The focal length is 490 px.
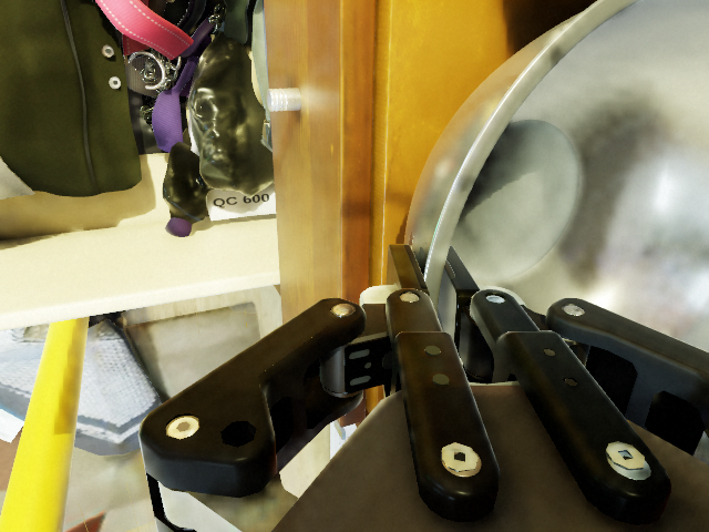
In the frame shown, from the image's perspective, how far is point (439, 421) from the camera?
0.080 metres

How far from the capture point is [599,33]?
7.57 inches

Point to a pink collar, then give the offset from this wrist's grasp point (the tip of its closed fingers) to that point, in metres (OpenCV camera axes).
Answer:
(134, 16), offset (-0.183, -0.184, 0.186)

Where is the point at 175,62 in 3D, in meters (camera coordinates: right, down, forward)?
(-0.153, -0.174, 0.420)

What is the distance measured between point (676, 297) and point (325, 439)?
5.518 ft

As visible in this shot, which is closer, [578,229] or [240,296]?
[578,229]

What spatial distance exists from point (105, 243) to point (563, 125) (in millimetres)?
385

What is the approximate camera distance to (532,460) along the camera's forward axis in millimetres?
81

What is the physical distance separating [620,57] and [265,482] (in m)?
0.219

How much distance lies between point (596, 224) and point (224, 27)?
340mm

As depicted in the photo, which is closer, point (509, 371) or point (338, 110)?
point (509, 371)

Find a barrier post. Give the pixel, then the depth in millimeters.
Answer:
[53, 452], 600 millimeters

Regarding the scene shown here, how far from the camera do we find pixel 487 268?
0.840 ft

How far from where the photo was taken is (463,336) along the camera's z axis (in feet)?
0.447

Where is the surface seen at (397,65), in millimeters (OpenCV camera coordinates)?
(17, -82, 201)

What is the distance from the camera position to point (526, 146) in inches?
9.25

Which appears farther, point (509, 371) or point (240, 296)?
point (240, 296)

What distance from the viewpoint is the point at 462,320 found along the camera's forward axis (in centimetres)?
13.7

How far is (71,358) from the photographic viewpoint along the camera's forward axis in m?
0.783
